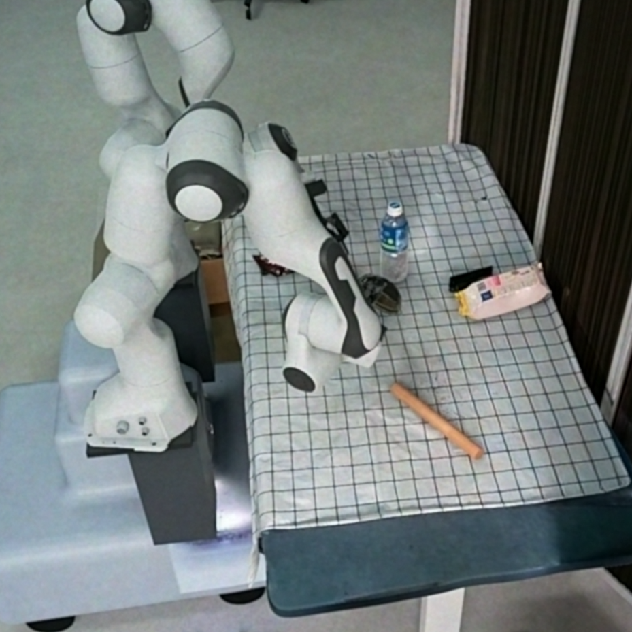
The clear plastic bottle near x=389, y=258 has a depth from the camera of 6.9 ft.
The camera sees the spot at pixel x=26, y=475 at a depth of 7.2 ft.
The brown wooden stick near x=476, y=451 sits 5.6 ft from the camera.
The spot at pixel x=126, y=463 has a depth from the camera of 6.8 ft.
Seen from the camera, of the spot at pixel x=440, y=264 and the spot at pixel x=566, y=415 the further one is the spot at pixel x=440, y=264.
